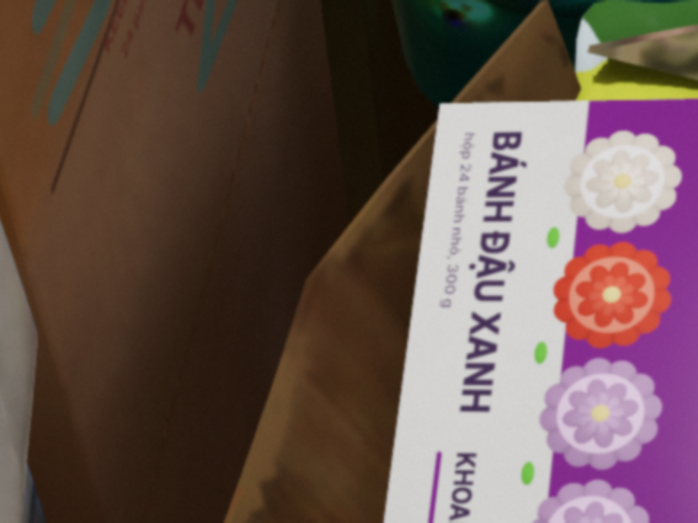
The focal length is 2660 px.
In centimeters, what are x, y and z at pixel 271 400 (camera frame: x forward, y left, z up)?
(105.5, 3.1, -5.5)

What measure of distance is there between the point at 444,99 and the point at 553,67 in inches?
8.46

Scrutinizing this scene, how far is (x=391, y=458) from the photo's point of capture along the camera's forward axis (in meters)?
1.080

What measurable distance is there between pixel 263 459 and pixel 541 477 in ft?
0.360

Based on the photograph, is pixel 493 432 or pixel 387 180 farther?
pixel 387 180

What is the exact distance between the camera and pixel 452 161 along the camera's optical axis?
1.097 metres

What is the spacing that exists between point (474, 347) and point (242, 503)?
112mm

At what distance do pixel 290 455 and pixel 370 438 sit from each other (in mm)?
42

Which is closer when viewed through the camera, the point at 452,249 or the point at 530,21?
the point at 452,249

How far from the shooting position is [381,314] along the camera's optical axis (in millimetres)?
1101

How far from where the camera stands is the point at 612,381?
1.030m

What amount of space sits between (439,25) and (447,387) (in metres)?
0.339

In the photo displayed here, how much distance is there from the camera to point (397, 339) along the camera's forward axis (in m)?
1.101

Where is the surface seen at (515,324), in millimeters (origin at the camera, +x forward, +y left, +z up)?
(1053, -66, -25)

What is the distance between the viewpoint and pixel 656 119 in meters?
1.083

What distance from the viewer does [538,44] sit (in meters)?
1.172

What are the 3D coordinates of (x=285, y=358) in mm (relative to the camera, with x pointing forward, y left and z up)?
(1067, 25, -39)

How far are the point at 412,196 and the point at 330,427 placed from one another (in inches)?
4.49

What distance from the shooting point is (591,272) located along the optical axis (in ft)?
3.465

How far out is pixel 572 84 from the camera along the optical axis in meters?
1.195
